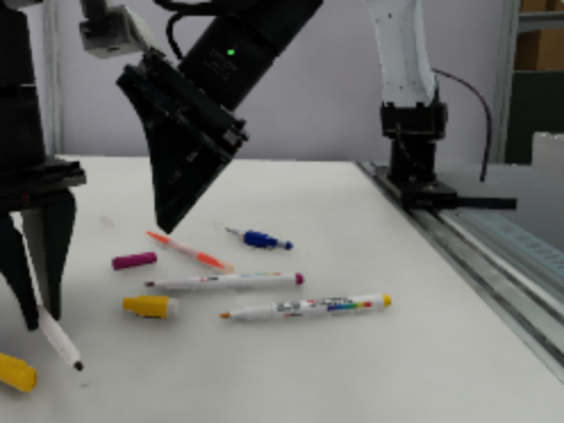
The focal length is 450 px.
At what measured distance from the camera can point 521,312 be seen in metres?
0.425

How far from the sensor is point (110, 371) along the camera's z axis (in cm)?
27.2

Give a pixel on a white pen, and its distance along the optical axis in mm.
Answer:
(205, 283), 386 mm

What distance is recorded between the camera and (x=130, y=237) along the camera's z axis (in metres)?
0.495

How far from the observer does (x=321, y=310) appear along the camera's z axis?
36.9 cm

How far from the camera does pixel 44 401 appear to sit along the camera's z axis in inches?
9.44

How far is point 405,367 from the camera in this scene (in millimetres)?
321

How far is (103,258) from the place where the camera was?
1.421 feet

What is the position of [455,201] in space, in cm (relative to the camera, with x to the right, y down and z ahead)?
(21.5, -2.6, 71.2)

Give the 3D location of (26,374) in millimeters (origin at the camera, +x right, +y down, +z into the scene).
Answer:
(-152, 93, 242)

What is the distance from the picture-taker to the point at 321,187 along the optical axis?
2.595 feet

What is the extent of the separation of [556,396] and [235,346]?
178mm

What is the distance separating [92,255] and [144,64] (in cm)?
23.4
